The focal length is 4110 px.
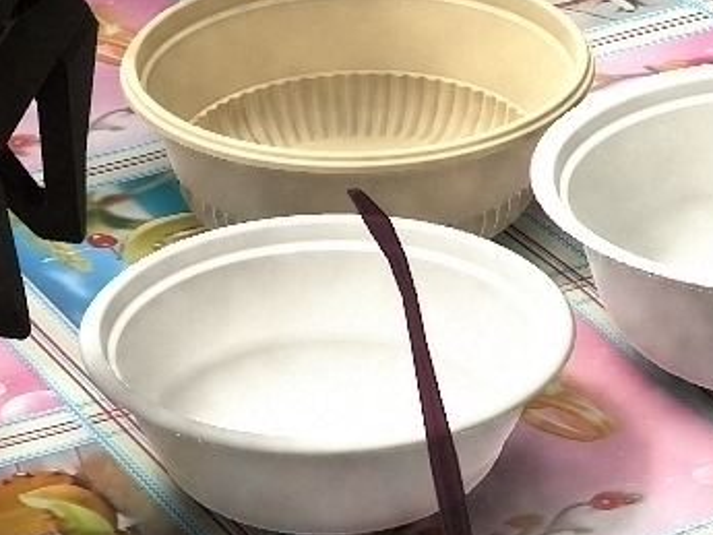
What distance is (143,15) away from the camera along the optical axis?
1.423m

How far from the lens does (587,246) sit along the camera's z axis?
1144 mm

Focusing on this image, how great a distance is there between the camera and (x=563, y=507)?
1126 millimetres

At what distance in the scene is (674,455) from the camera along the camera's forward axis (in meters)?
1.147

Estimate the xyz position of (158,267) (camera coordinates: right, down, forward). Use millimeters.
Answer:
(-56, 0, 1161)

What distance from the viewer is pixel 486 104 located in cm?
131.8

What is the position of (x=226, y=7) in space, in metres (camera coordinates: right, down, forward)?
(-0.042, -0.084, 1.318)

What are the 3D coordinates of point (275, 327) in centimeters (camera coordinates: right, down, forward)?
(-2.3, 1.7, 118.1)

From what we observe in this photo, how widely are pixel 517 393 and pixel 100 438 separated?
139 millimetres

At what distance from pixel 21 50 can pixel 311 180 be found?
8.55 inches

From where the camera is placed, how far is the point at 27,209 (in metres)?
1.081

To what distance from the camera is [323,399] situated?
117.7cm

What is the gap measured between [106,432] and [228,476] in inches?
3.34

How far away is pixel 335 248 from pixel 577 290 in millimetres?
92

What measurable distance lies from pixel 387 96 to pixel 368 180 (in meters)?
0.124

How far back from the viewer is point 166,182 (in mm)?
1309

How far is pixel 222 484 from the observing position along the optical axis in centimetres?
109.6
